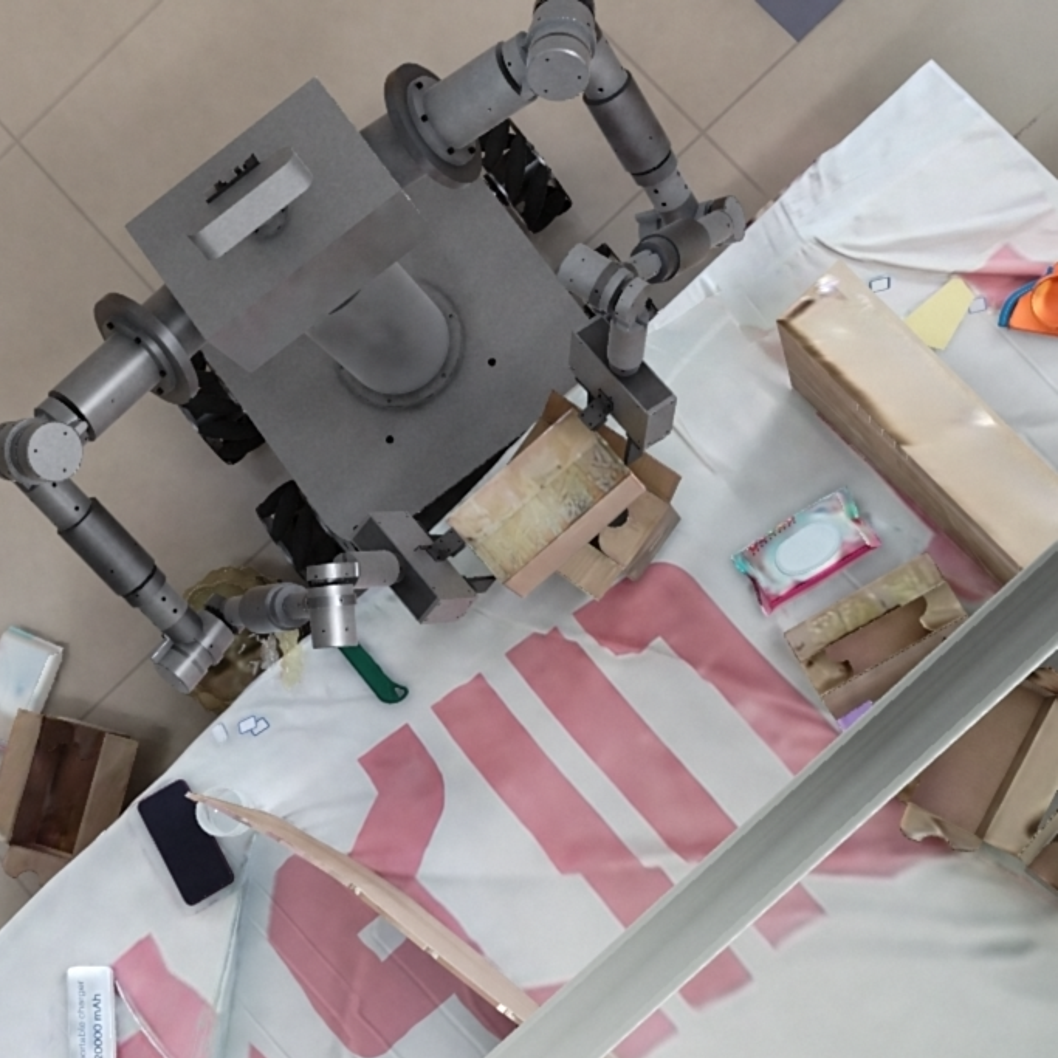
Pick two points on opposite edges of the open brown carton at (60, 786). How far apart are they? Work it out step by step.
Actual size ≈ 24.3 cm
Edge pixels: (35, 871), (80, 721)
Size in the image = √((80 − 35)² + (871 − 721)²) = 157 px
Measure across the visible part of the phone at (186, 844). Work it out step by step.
Actual size ≈ 16.7 cm
Edge pixels: (158, 790), (213, 895)
Size in the image = √((213 − 158)² + (895 − 790)²) = 119 px
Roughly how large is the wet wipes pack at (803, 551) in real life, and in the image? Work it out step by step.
Actual size ≈ 16.4 cm
Edge pixels: (752, 583), (859, 518)
Size in the image = √((859 − 752)² + (583 − 518)²) = 125 px
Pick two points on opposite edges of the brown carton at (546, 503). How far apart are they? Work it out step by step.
Actual size ≈ 21.2 cm
Edge pixels: (481, 561), (611, 447)
Size in the image = √((611 − 481)² + (561 − 447)²) = 173 px
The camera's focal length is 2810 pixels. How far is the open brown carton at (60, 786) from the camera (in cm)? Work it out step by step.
Depth = focal length × actual size / size in the image = 2810 × 24.3 / 157 = 434.9 cm
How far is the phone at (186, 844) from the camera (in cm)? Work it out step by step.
Depth = focal length × actual size / size in the image = 2810 × 16.7 / 119 = 394.3 cm
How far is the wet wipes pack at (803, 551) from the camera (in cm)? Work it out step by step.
Depth = focal length × actual size / size in the image = 2810 × 16.4 / 125 = 368.7 cm
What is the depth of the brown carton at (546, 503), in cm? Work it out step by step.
Depth = focal length × actual size / size in the image = 2810 × 21.2 / 173 = 344.3 cm
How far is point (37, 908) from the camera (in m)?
3.981
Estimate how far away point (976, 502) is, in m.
3.308
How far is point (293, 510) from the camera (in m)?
4.281
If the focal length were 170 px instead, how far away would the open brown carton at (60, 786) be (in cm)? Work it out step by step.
Depth = focal length × actual size / size in the image = 170 × 24.3 / 157 = 26.3 cm
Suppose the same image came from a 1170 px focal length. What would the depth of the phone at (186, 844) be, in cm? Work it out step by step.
Depth = focal length × actual size / size in the image = 1170 × 16.7 / 119 = 164.2 cm
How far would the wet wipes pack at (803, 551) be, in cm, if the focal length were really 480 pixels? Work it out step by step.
Depth = focal length × actual size / size in the image = 480 × 16.4 / 125 = 63.0 cm
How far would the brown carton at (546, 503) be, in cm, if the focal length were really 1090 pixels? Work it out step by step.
Depth = focal length × actual size / size in the image = 1090 × 21.2 / 173 = 133.6 cm
